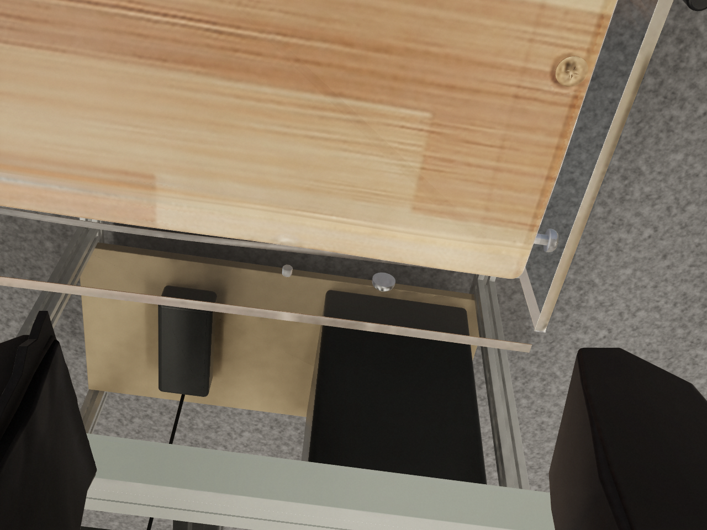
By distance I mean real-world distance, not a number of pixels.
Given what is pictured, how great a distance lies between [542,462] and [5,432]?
1186 millimetres

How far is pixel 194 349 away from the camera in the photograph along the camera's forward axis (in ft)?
2.96

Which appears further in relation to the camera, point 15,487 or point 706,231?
point 706,231

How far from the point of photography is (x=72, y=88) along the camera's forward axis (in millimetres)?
200

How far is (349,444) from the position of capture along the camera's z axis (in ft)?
2.35

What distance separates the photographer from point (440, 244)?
0.23 metres

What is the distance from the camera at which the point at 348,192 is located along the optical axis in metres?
0.21

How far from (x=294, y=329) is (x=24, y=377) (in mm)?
853

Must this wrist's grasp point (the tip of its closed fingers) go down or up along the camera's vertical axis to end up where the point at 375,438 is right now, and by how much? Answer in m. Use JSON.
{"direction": "down", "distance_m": 0.142}

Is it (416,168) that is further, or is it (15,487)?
(416,168)

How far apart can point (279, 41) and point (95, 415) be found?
869mm

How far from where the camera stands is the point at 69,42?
193 millimetres

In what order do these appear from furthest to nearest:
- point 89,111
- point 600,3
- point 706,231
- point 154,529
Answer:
point 154,529 > point 706,231 > point 89,111 > point 600,3

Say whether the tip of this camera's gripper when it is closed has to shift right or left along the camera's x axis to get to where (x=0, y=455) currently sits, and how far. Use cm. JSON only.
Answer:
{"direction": "left", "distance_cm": 2.7}

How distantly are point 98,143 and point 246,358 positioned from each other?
2.511 ft

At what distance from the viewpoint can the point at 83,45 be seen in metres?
0.19

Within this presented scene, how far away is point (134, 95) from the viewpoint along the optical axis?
201 millimetres

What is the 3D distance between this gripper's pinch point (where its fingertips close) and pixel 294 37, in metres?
0.12

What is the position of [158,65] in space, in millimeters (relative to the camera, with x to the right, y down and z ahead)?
(-48, -49, 196)

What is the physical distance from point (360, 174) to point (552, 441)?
3.361 ft

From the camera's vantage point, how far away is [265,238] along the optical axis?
22.6cm

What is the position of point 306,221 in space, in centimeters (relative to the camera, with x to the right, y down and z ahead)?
(-1.3, -1.2, 22.2)

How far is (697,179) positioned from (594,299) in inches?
7.62

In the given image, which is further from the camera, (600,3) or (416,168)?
(416,168)

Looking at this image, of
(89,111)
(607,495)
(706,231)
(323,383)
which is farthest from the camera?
(706,231)

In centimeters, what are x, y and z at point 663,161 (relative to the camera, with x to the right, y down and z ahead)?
(34.0, -11.4, 87.8)

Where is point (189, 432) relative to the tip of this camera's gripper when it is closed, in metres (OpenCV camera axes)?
(-0.237, 0.232, 1.081)
